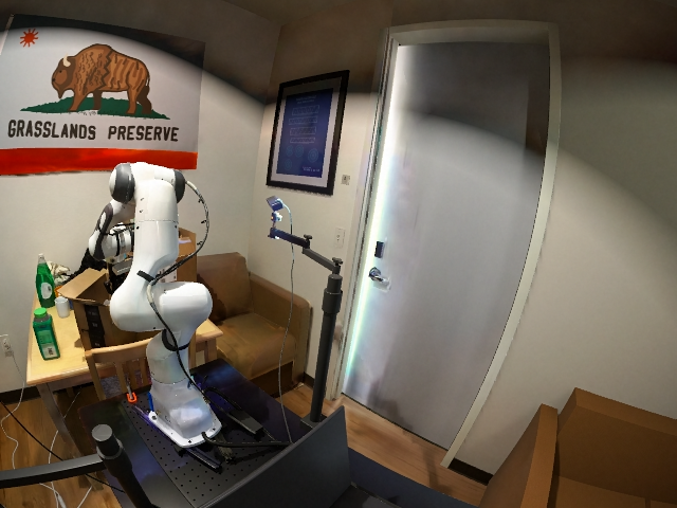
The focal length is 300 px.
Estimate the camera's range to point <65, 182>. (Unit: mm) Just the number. 1126
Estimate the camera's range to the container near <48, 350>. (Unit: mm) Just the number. 674
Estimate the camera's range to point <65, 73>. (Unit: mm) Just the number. 896
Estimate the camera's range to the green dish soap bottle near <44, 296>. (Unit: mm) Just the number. 945
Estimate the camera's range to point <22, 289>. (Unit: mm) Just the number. 1003
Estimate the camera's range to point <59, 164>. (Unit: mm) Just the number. 1060
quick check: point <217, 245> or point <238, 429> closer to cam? point <238, 429>
